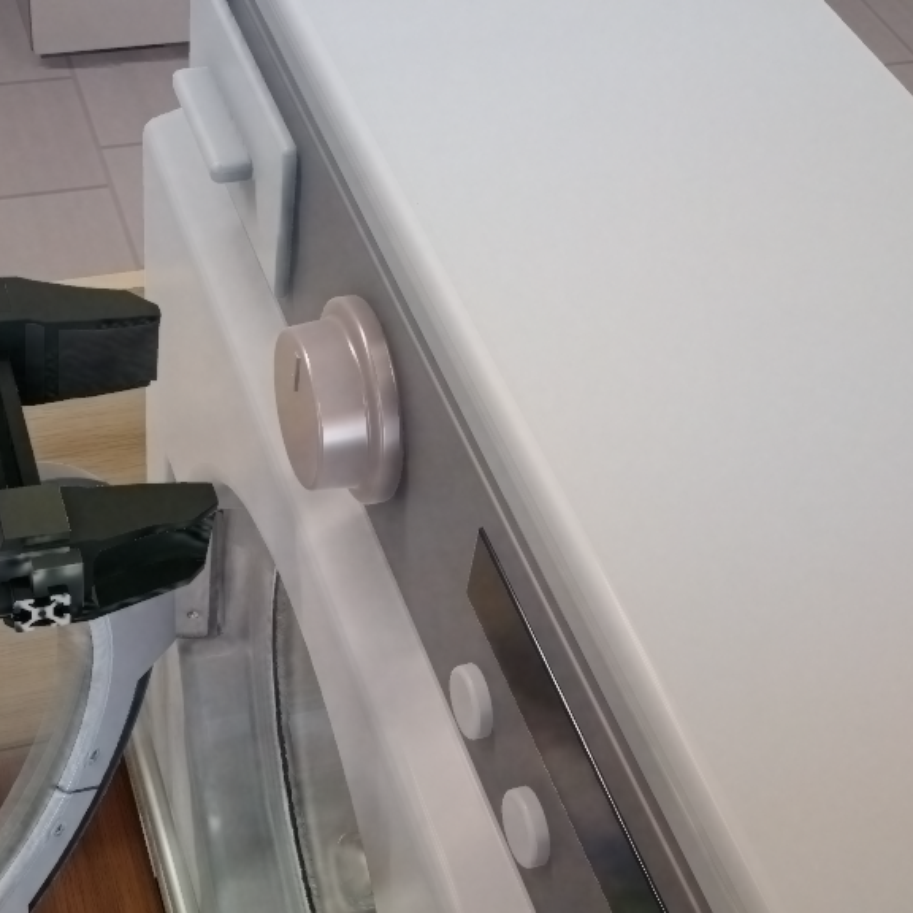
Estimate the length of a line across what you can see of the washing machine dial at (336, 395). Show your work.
Real size ≈ 4.5 cm
Edge pixels: (324, 307), (351, 494)
Size in pixels = √((351 - 324)² + (494 - 307)²) = 189 px
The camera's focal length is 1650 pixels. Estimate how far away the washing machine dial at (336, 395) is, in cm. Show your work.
Depth = focal length · real size / size in pixels = 1650 · 4.5 / 189 = 39.3 cm
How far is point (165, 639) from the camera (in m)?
0.635
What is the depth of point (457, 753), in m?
0.371
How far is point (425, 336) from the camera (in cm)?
35.4
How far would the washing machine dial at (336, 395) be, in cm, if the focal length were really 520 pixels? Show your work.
Depth = focal length · real size / size in pixels = 520 · 4.5 / 189 = 12.4 cm
